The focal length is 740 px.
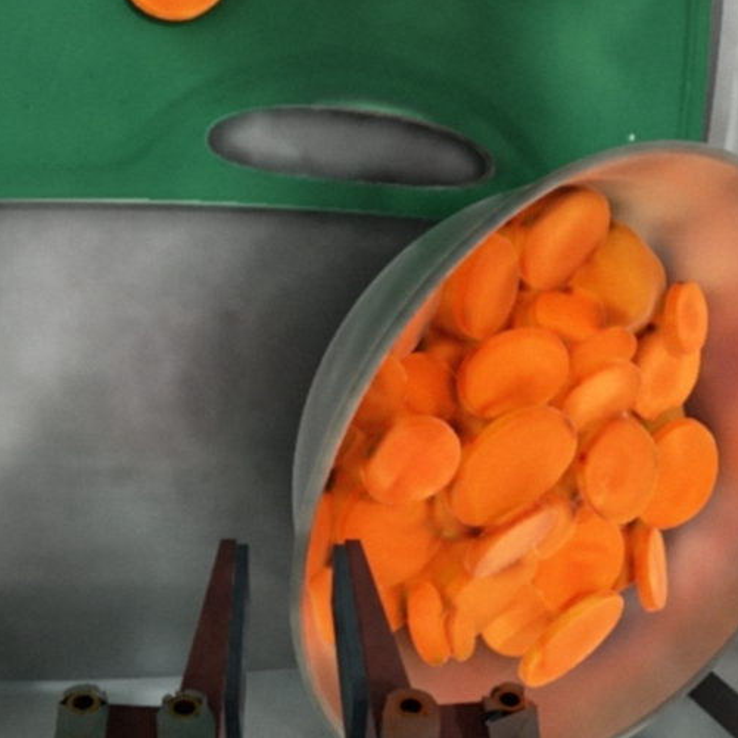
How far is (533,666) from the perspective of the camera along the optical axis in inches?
10.13

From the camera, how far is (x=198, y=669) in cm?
13.2

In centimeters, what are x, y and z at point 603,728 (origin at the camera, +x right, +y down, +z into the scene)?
(10.0, 14.5, 26.9)

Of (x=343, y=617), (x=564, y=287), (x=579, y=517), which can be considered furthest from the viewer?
(x=579, y=517)

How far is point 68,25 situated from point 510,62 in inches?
5.86

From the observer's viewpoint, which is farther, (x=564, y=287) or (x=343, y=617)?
(x=564, y=287)

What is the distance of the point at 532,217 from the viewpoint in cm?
22.0

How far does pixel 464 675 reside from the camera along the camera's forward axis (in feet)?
0.930

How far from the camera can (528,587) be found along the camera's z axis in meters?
0.264

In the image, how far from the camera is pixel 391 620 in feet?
0.821

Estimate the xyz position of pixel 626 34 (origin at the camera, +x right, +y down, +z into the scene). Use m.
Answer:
(0.105, -0.132, 0.261)

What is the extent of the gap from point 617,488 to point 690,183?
105 millimetres

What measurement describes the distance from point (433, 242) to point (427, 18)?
0.279 ft

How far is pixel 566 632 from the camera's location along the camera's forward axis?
0.848ft

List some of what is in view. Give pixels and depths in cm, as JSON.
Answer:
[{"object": "carrot slice", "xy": [510, 452], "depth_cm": 21.9}]

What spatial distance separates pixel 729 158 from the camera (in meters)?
0.188

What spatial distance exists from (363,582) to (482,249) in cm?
10.5
